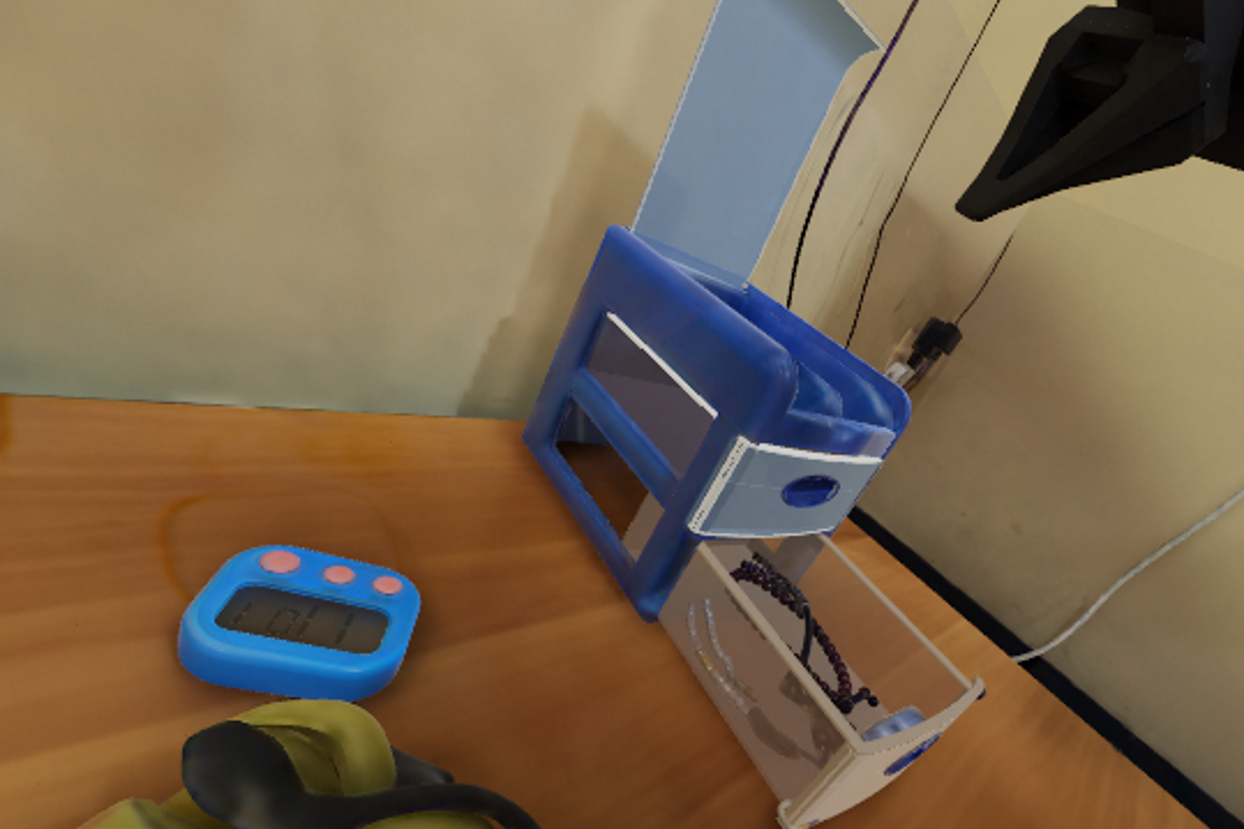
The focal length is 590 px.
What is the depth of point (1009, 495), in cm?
98.5
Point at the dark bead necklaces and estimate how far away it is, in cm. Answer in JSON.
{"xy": [776, 587], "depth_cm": 38.9}
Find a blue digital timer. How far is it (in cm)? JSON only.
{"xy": [245, 620], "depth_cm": 20.3}
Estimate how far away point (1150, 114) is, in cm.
20.8
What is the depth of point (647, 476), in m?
0.324
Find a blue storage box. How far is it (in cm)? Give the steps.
Pixel: (735, 421)
Edge pixels: (680, 96), (796, 826)
Size in the image = sqrt((796 - 680)^2 + (826 - 96)^2) = 739 px
True size: about 37.9 cm
Depth = focal length * true size / size in the image = 590 * 37.9 / 739 = 30.3 cm
